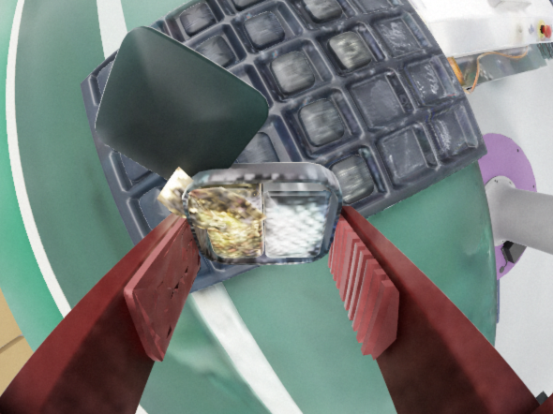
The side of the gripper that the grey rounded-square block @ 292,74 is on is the right.
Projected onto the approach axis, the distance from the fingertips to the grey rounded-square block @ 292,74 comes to 17 cm.
